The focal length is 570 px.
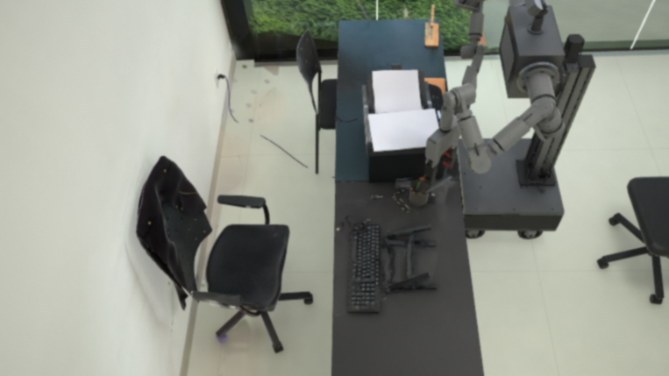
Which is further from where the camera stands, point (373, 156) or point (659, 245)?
point (659, 245)

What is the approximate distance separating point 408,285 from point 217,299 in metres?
0.833

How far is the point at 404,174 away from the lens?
8.907 ft

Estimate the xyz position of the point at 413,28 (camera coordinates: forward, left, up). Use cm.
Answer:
(340.1, -46.8, 94.6)

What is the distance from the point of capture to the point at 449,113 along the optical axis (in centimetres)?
215.3

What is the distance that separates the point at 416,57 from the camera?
10.679ft

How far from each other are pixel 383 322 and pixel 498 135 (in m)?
0.877

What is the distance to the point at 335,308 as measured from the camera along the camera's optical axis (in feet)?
7.863

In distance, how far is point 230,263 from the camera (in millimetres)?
2803

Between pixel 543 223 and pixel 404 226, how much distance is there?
940 mm

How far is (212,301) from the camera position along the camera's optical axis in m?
2.504

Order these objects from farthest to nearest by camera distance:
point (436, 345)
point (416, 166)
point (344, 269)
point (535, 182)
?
point (535, 182)
point (416, 166)
point (344, 269)
point (436, 345)

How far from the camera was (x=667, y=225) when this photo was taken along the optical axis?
2830 mm

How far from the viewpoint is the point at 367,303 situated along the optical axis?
237.7 centimetres

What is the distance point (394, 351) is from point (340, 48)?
181.0 centimetres

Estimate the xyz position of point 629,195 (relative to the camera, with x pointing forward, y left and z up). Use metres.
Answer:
(2.986, -1.539, -0.037)

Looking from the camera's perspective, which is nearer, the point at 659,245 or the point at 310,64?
the point at 659,245

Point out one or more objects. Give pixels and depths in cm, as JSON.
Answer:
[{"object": "black armchair", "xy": [256, 252], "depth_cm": 282.7}, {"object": "black chair", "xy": [330, 113], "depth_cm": 341.1}, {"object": "black keyboard", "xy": [359, 258], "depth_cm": 250.4}, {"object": "black laptop stand", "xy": [409, 282], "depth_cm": 236.5}, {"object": "wooden stand", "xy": [430, 31], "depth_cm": 332.7}]
